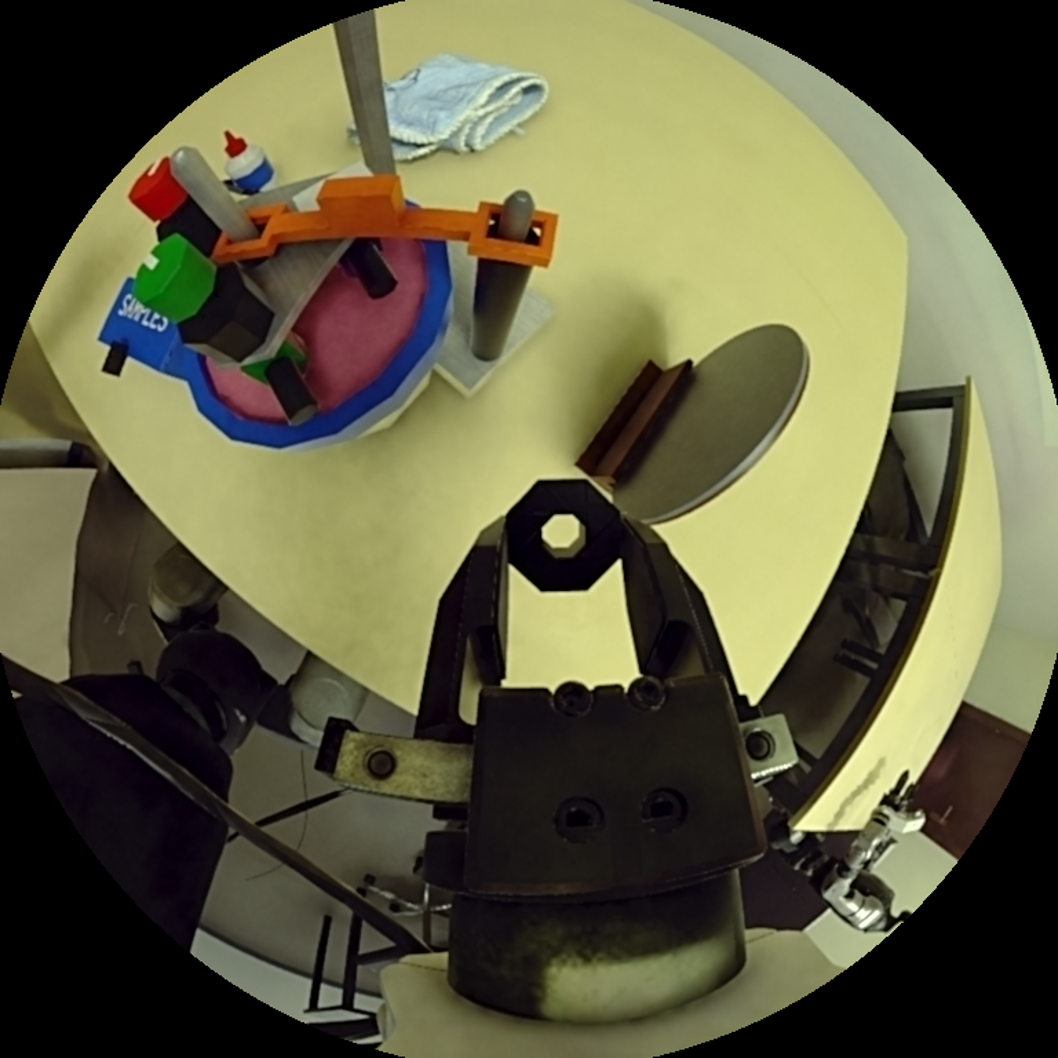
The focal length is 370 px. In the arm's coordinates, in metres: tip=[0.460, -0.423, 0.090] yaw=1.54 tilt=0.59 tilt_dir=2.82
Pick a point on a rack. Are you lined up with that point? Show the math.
Rack: at (619, 429)
Where the gripper would land: (511, 505)
Gap right in the picture ≈ 0.077 m
Gap up in the picture ≈ 0.053 m
Picture right, in the arm's axes = (cos(yaw), sin(yaw)) = (cos(1.54), sin(1.54)) = (0.031, 1.000)
Picture up, in the arm's axes = (-sin(yaw), cos(yaw)) = (-1.000, 0.031)
Move = gap right * picture right + gap up * picture up = 0.077 * (0.031, 1.000) + 0.053 * (-1.000, 0.031) = (-0.051, 0.079) m
New position = tip + move = (0.460, -0.423) + (-0.051, 0.079) = (0.409, -0.344) m
Distance to move = sqrt((-0.051)^2 + 0.079^2) = 0.094 m
Lined up (within 0.02 m)? 0.094 >= 0.02, so no
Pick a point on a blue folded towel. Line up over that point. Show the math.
Blue folded towel: at (431, 116)
Where the gripper would land: (511, 505)
Gap right in the picture ≈ -0.068 m
Gap up in the picture ≈ 0.323 m
Picture right, in the arm's axes = (cos(yaw), sin(yaw)) = (cos(1.54), sin(1.54)) = (0.031, 1.000)
Picture up, in the arm's axes = (-sin(yaw), cos(yaw)) = (-1.000, 0.031)
Move = gap right * picture right + gap up * picture up = -0.068 * (0.031, 1.000) + 0.323 * (-1.000, 0.031) = (-0.325, -0.058) m
New position = tip + move = (0.460, -0.423) + (-0.325, -0.058) = (0.135, -0.481) m
Distance to move = sqrt((-0.325)^2 + (-0.058)^2) = 0.330 m
Lined up before the move (within 0.02 m)? 0.330 >= 0.02, so no
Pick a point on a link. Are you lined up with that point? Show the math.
Link: at (343, 196)
Where the gripper would land: (511, 505)
Gap right in the picture ≈ -0.071 m
Gap up in the picture ≈ 0.109 m
Picture right, in the arm's axes = (cos(yaw), sin(yaw)) = (cos(1.54), sin(1.54)) = (0.031, 1.000)
Picture up, in the arm's axes = (-sin(yaw), cos(yaw)) = (-1.000, 0.031)
Move = gap right * picture right + gap up * picture up = -0.071 * (0.031, 1.000) + 0.109 * (-1.000, 0.031) = (-0.111, -0.068) m
New position = tip + move = (0.460, -0.423) + (-0.111, -0.068) = (0.349, -0.491) m
Distance to move = sqrt((-0.111)^2 + (-0.068)^2) = 0.130 m
Lined up (within 0.02 m)? 0.130 >= 0.02, so no
